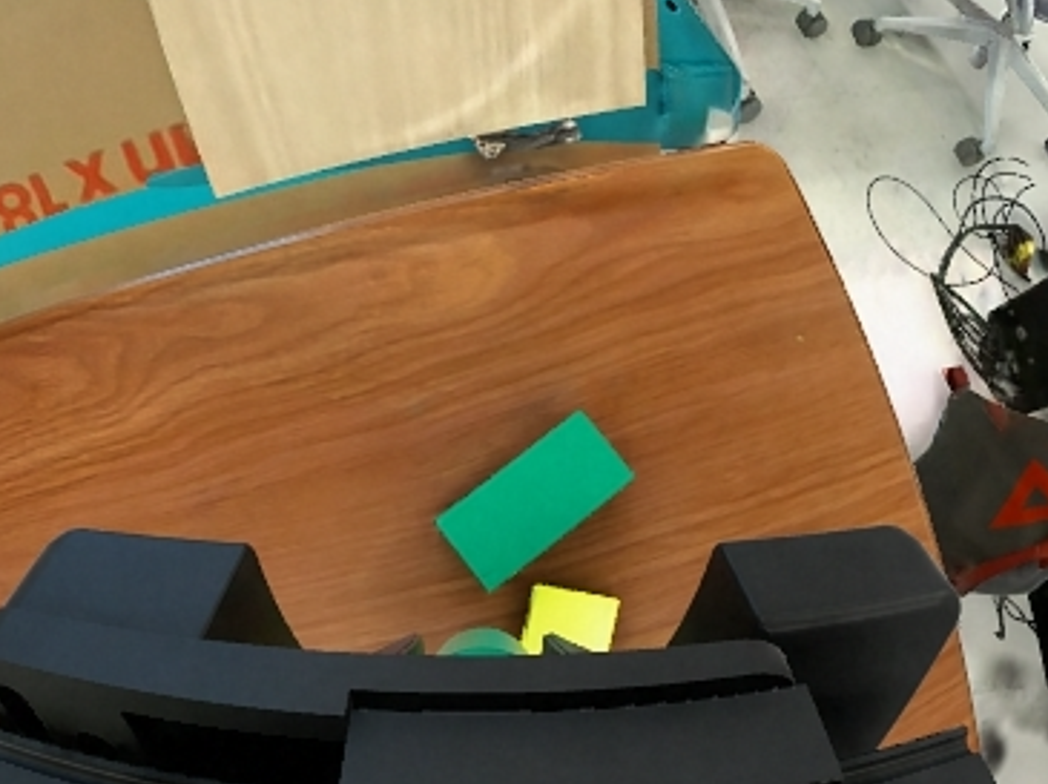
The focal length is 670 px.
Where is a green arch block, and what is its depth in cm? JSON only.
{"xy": [544, 495], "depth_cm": 20.7}
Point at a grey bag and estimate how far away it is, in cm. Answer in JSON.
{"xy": [1017, 526], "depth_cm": 67.7}
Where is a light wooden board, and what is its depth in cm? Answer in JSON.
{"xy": [440, 27], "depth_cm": 27.2}
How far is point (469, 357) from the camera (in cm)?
25.3
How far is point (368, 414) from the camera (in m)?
0.246
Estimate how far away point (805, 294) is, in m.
0.261
